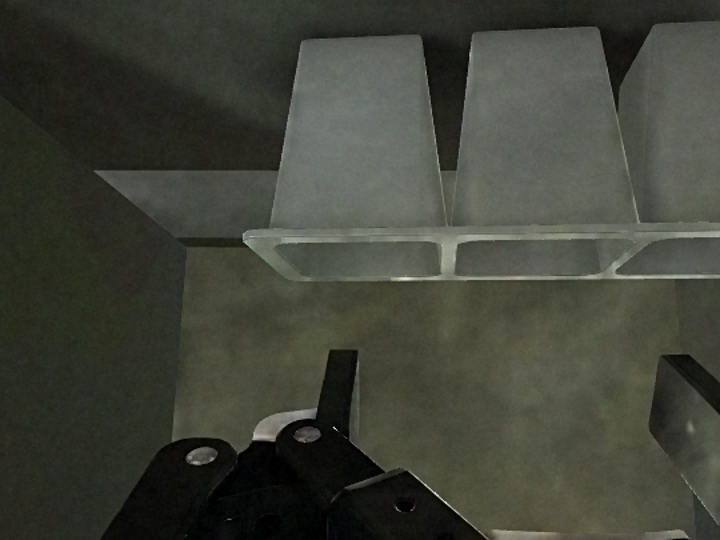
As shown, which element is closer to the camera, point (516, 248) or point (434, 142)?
point (434, 142)

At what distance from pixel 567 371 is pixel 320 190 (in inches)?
9.94

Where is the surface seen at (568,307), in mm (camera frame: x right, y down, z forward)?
(117, 21, 368)

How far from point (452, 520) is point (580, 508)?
29.4cm

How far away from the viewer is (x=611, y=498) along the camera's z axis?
345 millimetres

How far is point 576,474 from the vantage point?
348 millimetres

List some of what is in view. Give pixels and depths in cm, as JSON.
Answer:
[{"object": "three-compartment tray", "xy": [546, 104], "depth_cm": 15.3}]

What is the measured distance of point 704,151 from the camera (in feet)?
0.475

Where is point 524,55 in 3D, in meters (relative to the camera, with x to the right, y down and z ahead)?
(0.040, -0.052, 0.158)

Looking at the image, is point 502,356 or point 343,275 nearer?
point 343,275

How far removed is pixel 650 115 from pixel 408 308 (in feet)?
0.758

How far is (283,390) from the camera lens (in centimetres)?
36.5

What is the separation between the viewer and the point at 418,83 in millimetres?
159

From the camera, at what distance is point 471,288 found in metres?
0.372

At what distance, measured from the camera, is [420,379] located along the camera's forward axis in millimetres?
363

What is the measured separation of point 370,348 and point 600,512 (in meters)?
0.149

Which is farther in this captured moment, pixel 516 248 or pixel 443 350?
pixel 443 350

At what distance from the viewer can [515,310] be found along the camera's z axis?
36.9 cm
